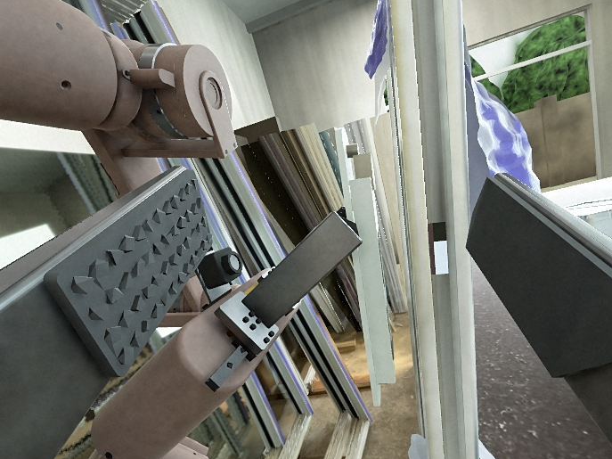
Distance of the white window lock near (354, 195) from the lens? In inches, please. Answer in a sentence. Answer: In camera coordinates, the white window lock near (354, 195) has a depth of 7.1 in.
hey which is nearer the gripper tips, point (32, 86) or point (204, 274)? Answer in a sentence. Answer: When point (32, 86) and point (204, 274) are compared by distance to the fingertips, the closer is point (204, 274).
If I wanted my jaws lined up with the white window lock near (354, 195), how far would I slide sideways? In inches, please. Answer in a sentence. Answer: I need to move sideways to line up with the white window lock near (354, 195), and the move is 0.3 in to the right.
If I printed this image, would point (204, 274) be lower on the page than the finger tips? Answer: Yes.
